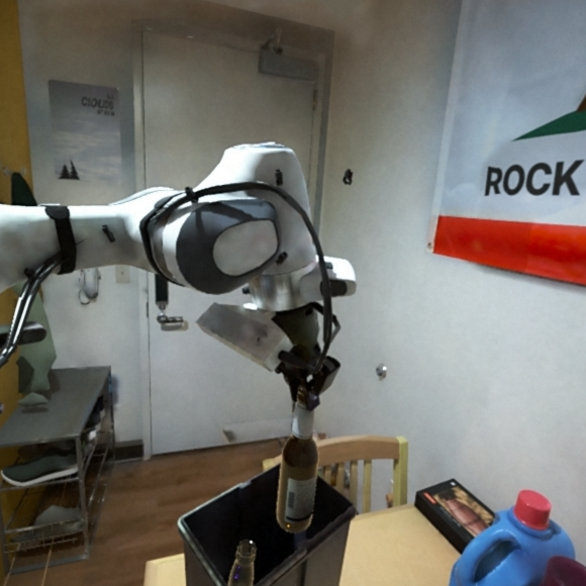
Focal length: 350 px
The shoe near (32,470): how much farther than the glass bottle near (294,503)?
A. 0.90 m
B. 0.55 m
A. 0.90 m
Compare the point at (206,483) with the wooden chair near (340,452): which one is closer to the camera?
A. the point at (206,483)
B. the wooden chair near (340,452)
B. the wooden chair near (340,452)
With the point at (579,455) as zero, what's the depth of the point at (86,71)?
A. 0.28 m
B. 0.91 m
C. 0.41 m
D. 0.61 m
B. 0.91 m
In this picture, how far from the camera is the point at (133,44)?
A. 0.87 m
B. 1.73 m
B. 1.73 m
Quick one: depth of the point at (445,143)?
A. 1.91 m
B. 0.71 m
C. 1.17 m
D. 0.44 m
C. 1.17 m
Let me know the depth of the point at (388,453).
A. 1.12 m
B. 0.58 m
A. 1.12 m
